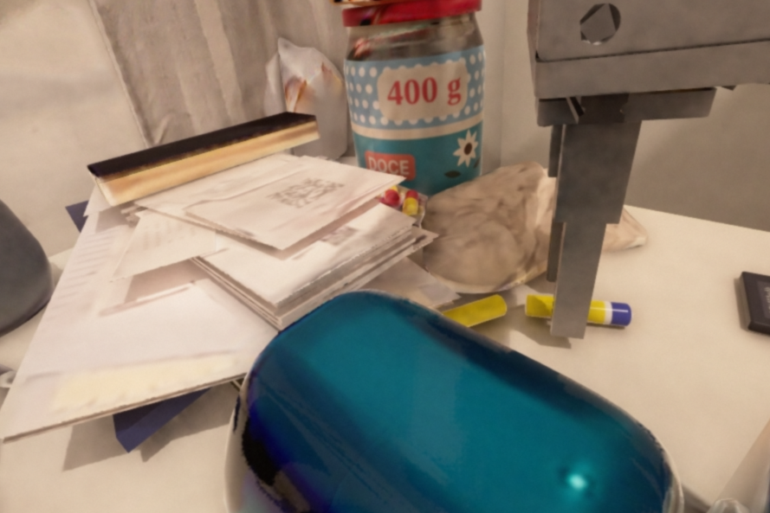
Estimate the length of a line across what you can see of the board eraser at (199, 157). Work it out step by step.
True size ≈ 13.9 cm
Endpoints: (96, 186), (318, 126)
Apparent size = √((318 − 96)² + (186 − 126)²) = 230 px
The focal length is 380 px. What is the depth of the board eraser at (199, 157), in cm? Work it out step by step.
Distance = focal length × true size / apparent size = 380 × 13.9 / 230 = 23.0 cm
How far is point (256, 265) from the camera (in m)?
0.141
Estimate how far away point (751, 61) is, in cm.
5.5
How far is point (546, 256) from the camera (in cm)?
20.8
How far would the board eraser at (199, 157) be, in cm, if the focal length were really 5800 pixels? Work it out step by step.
Distance = focal length × true size / apparent size = 5800 × 13.9 / 230 = 350.5 cm
